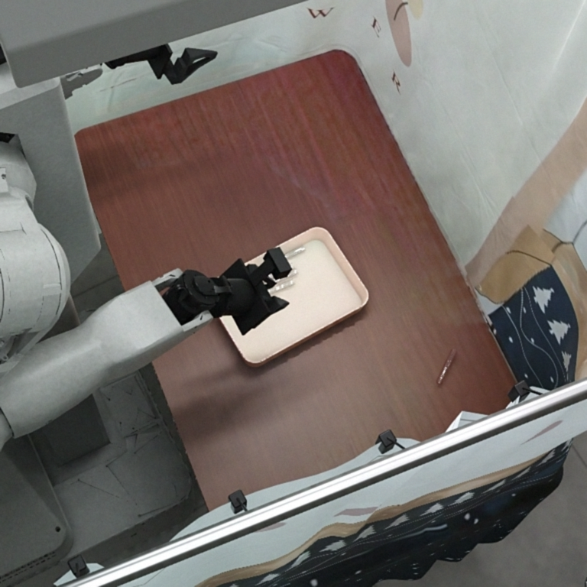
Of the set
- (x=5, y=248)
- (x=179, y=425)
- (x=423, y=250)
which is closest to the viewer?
(x=5, y=248)

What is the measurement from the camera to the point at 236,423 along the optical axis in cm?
197.2

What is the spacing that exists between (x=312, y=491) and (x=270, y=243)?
1.17 meters

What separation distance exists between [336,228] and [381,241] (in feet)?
0.29

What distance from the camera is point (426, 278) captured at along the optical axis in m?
2.10

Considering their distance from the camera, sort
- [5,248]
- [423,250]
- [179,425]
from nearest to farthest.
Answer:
1. [5,248]
2. [179,425]
3. [423,250]

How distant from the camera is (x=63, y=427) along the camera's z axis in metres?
2.21

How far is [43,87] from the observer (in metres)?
1.16

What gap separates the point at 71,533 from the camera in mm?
2329

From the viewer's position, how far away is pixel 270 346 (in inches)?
79.75

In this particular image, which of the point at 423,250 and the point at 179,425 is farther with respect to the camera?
the point at 423,250

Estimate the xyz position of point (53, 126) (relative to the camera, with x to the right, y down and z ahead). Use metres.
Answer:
(-0.261, -0.182, 1.223)

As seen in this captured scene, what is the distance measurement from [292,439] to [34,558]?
2.107 ft

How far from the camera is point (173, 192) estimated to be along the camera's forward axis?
2.14 meters

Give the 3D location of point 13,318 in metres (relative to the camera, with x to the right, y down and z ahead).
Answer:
(-0.288, 0.026, 1.155)

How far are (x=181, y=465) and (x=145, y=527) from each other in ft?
0.51

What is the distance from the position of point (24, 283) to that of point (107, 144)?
1062mm

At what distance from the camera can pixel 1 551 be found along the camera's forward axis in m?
2.22

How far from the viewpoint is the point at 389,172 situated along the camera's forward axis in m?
2.18

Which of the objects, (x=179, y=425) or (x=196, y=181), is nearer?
(x=179, y=425)

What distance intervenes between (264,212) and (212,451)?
0.47m

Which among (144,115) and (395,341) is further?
(144,115)

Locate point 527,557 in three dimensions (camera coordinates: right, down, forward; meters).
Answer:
(0.550, 0.622, 2.649)
